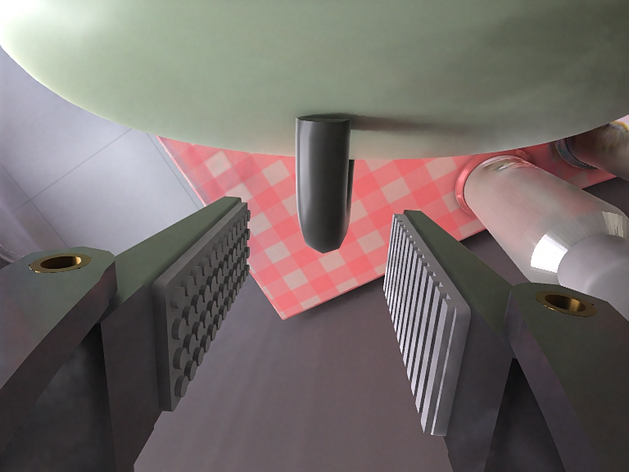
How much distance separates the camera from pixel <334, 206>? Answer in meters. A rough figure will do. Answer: 0.13
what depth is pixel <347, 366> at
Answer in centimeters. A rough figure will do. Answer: 54
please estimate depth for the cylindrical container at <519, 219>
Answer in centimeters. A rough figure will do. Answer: 39
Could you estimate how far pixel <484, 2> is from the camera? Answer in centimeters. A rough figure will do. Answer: 8
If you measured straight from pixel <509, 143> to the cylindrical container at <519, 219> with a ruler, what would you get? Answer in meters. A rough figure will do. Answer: 0.25
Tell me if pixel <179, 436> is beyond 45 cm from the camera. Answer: yes
